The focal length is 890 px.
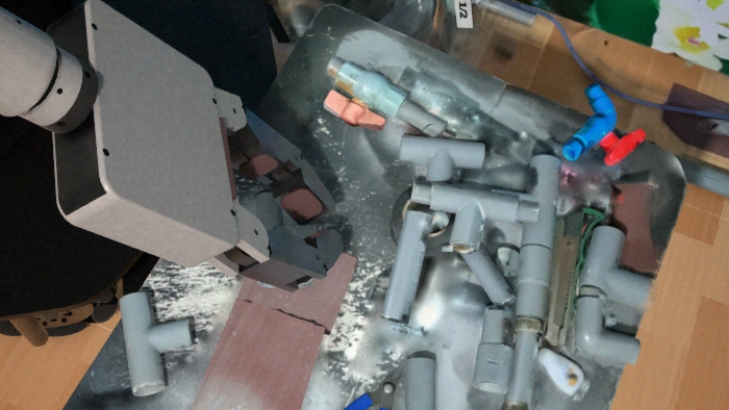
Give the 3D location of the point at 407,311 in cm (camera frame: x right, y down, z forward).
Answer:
(3.8, 9.4, 78.5)

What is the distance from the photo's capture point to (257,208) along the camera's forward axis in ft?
2.568

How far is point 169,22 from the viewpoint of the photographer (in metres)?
0.976

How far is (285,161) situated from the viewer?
0.730m

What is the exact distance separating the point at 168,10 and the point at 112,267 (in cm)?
30.7

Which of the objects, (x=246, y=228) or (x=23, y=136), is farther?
(x=23, y=136)

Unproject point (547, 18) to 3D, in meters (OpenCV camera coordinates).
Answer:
(0.271, -0.278, 1.318)

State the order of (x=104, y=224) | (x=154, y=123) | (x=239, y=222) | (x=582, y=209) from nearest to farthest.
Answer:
(x=104, y=224) < (x=154, y=123) < (x=239, y=222) < (x=582, y=209)

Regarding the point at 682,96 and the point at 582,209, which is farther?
the point at 682,96

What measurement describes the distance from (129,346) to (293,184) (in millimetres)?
195

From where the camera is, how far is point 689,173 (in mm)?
1206

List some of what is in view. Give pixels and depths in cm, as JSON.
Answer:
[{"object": "grey tee pipe fitting", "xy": [153, 340], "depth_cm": 75.9}, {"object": "pale blue-green valve", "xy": [370, 83], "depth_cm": 87.9}, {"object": "blue cable", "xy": [625, 96], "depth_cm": 127.3}, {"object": "reddish-brown sandpaper sheet", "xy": [249, 351], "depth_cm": 78.0}]

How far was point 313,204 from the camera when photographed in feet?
2.492

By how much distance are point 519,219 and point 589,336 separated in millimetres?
122

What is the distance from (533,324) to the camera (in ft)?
2.558

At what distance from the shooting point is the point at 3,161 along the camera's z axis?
88.9 centimetres

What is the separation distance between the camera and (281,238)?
668 millimetres

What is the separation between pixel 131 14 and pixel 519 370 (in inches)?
22.32
